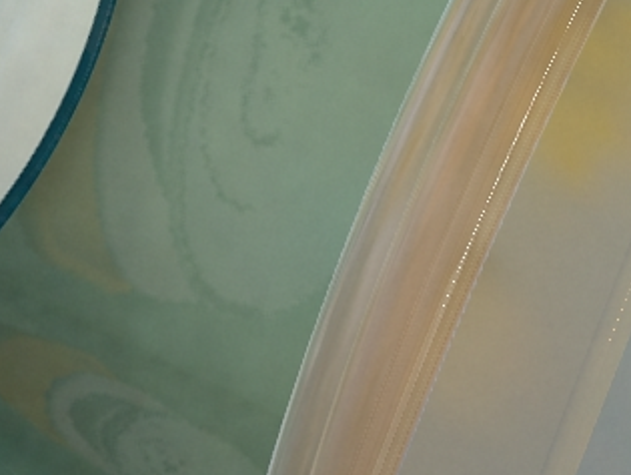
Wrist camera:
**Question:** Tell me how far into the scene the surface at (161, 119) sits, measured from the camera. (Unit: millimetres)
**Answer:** 346

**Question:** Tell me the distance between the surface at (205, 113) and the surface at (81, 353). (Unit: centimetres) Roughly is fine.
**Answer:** 7

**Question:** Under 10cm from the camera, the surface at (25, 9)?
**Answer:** Nope

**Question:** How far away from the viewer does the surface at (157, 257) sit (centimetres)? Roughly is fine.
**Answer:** 35

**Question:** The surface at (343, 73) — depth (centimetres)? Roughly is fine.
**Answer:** 32

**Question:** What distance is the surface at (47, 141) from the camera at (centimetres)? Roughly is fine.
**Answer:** 33

